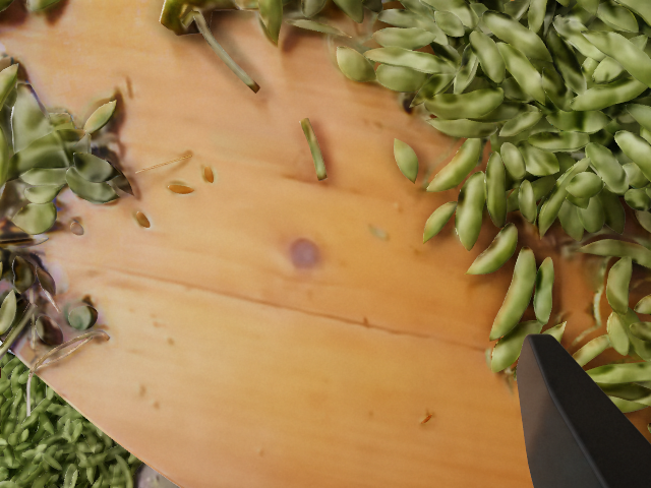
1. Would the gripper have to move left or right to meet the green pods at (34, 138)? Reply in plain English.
The answer is left.
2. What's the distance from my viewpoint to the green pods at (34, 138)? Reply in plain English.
The camera is 15.2 inches from the green pods at (34, 138).
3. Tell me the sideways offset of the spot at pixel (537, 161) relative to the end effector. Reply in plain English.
Maybe 4.7 inches to the right.
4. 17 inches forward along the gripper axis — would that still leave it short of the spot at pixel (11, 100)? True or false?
false
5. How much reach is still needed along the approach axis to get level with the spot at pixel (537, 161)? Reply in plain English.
9.0 inches from the fingertips.
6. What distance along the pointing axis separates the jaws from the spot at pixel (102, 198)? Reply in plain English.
Around 8.9 inches forward.
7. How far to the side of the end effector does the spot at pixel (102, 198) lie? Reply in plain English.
Looks like 4.2 inches to the left.
